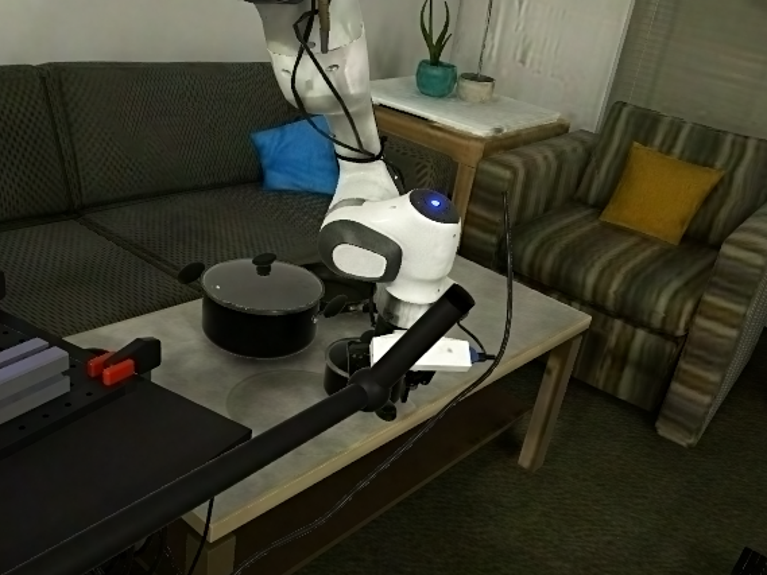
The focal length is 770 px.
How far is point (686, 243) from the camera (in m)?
2.46
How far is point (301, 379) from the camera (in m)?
1.42
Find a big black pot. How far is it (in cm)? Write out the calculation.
Location: (283, 342)
Edge pixels: (201, 325), (317, 327)
Apparent span = √((317 - 201)² + (327 - 325)²) = 116 px
Physical span ≈ 22.0 cm
Distance = focal length × physical span / apparent span = 770 × 22.0 / 116 = 146.0 cm
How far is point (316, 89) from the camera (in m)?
0.85
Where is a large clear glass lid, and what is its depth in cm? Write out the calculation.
Location: (282, 279)
Edge pixels: (199, 284), (323, 284)
Apparent span = 323 - 199 = 124 px
Physical span ≈ 23.5 cm
Distance = focal length × physical span / apparent span = 770 × 23.5 / 124 = 145.9 cm
